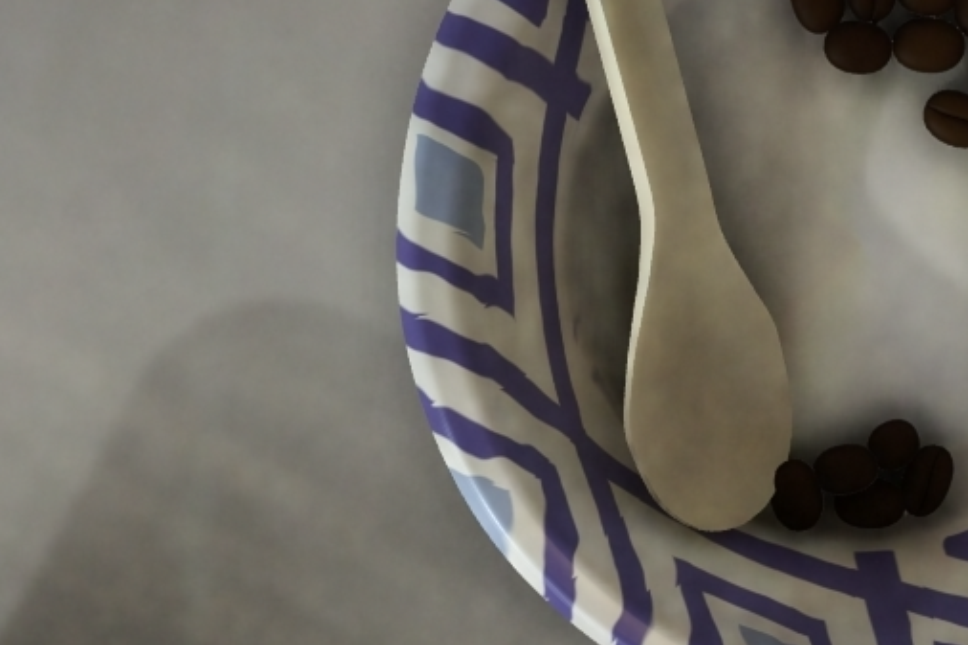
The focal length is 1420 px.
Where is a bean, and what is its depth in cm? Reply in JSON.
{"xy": [936, 46], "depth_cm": 22.9}
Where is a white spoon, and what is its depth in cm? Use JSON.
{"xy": [704, 404], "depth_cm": 24.1}
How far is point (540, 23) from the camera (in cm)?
20.5
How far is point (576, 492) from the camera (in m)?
0.22
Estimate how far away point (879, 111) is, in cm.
23.7
